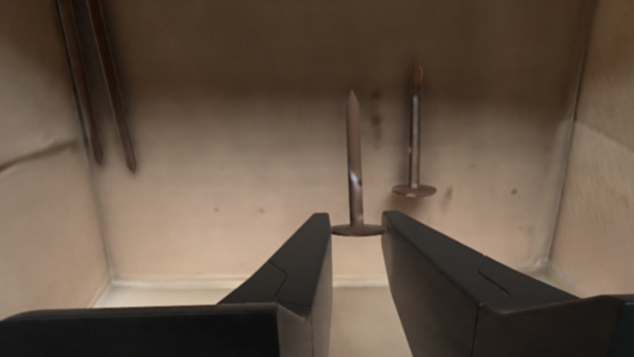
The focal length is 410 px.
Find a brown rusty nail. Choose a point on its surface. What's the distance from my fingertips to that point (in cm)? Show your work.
Where the fingertips would meet: pixel (350, 231), depth ≈ 11.0 cm
Brown rusty nail: pixel (414, 157), depth ≈ 13.7 cm
Ahead = object depth - fingertip depth = 13.7 - 11.0 = 2.7 cm
Right of the fingertips ≈ 2.5 cm
Down from the fingertips ≈ -2.1 cm
Straight-line distance = sqrt(ahead^2 + right^2 + down^2) = sqrt(2.7^2 + 2.5^2 + (-2.1)^2) = 4.2 cm
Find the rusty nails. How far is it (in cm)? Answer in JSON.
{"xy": [107, 63], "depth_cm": 13.1}
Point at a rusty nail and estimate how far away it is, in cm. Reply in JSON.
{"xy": [355, 202], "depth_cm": 10.2}
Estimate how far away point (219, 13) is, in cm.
12.9
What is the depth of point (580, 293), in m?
0.141
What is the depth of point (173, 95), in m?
0.138
